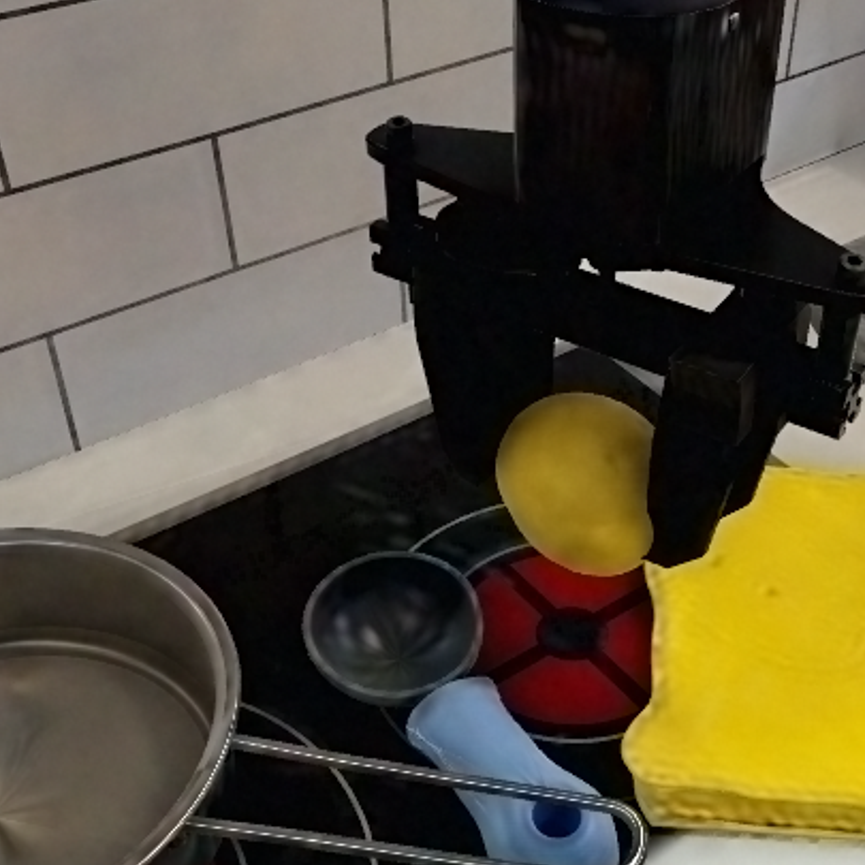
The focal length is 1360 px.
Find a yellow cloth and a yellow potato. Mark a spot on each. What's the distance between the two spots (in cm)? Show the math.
Yellow cloth: pixel (842, 720), depth ≈ 27.5 cm
Yellow potato: pixel (601, 464), depth ≈ 25.2 cm
Difference across the image ≈ 7.0 cm
Depth difference = 27.5 − 25.2 = 2.3 cm
Straight-line distance = √(difference across the image² + depth difference²) = √(7.0² + 2.3²) = 7.4 cm
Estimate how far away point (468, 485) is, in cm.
33.6
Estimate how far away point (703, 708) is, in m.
0.27
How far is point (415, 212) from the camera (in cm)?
26.3
